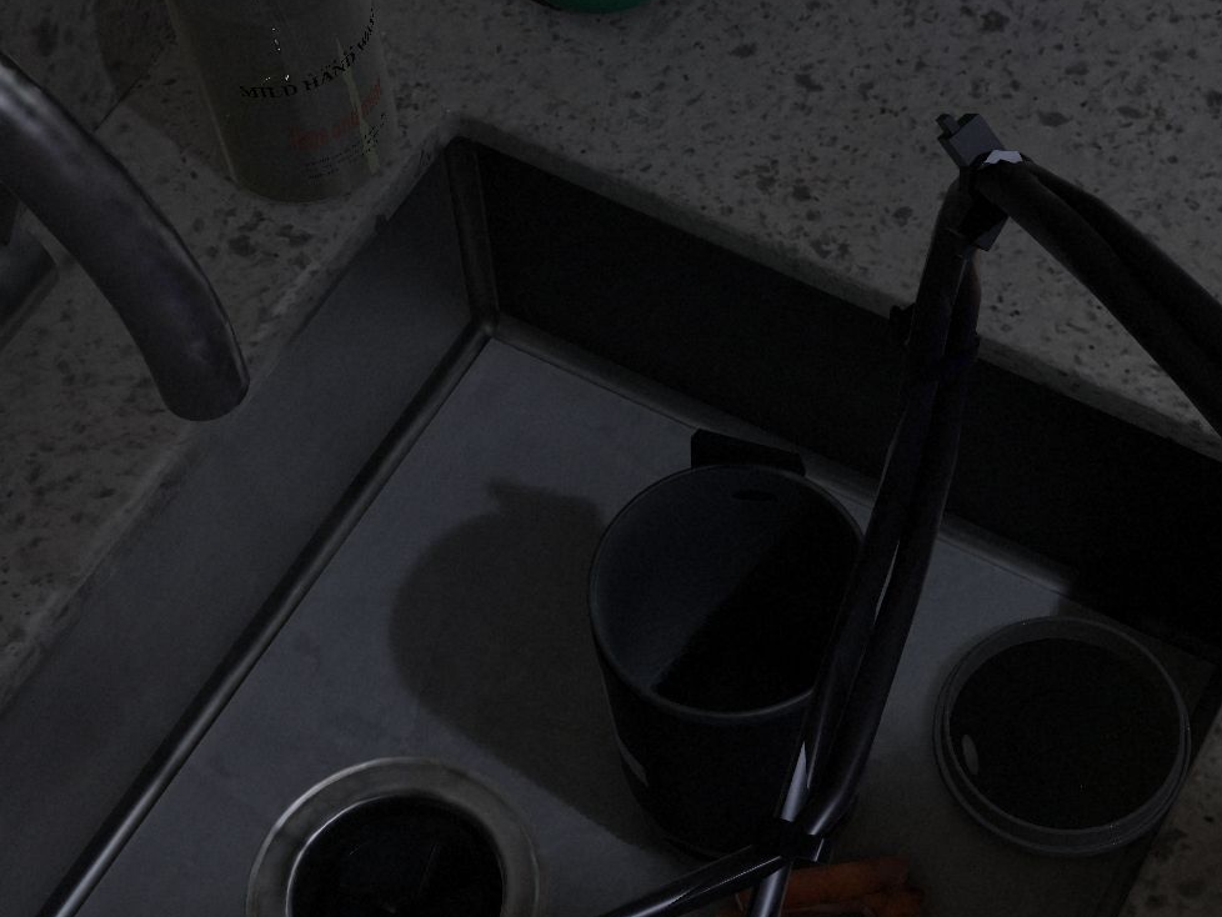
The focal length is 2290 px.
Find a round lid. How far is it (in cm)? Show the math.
Location: (1055, 692)
Edges: (1007, 844), (1115, 628)
Size in pixels = sqrt((1115 - 1007)^2 + (844 - 628)^2) = 241 px
Physical size: about 10.8 cm
Distance from the camera = focal length * physical size / size in pixels = 2290 * 10.8 / 241 = 102.6 cm
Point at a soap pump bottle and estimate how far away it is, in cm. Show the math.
Location: (301, 131)
Edges: (196, 93), (382, 50)
Size in pixels = sqrt((382 - 196)^2 + (93 - 50)^2) = 191 px
Physical size: about 7.3 cm
Distance from the camera = focal length * physical size / size in pixels = 2290 * 7.3 / 191 = 87.5 cm
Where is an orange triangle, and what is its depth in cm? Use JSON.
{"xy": [889, 876], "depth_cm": 93.6}
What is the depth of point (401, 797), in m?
0.98
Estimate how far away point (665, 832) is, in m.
0.94
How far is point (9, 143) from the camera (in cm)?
53.1
